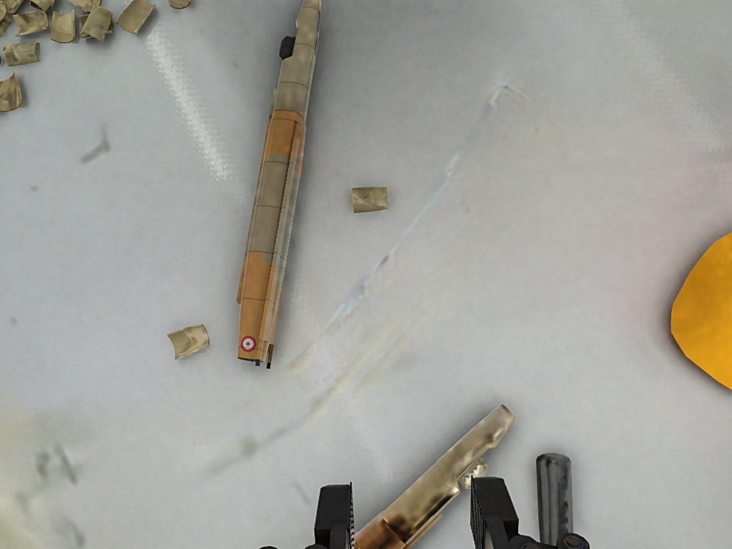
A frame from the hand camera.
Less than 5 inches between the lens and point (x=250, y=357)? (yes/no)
no
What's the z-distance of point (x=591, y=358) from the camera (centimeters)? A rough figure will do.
Estimated at 24 centimeters.
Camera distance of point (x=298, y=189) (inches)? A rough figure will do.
Around 10 inches.
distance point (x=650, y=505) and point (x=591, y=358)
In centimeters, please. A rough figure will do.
Straight line: 6 centimeters.
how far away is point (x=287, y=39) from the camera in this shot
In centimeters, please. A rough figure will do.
Depth: 26 centimeters.
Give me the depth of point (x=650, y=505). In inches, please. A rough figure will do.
Roughly 9 inches.
